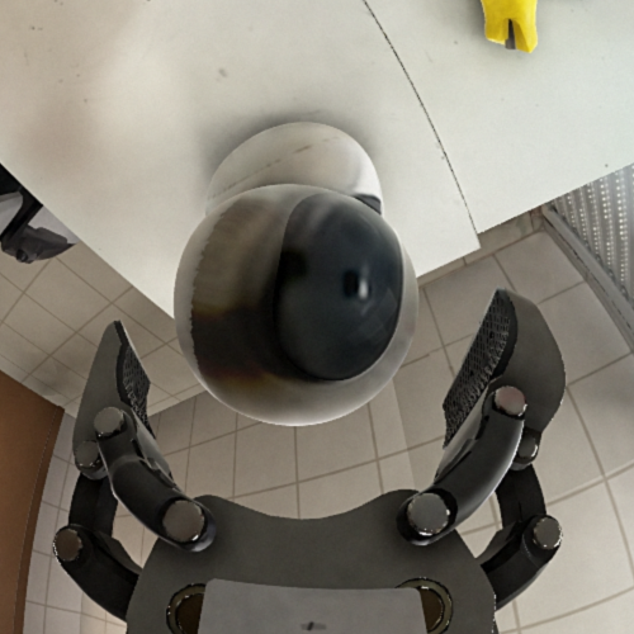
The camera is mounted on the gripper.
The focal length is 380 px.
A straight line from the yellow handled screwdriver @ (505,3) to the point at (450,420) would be 0.16 metres long.
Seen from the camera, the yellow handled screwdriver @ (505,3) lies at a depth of 0.09 metres.
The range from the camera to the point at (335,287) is 0.09 metres.
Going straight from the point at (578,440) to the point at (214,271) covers 1.14 metres.
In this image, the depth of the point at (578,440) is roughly 0.85 metres.
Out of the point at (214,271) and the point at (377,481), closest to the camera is the point at (214,271).
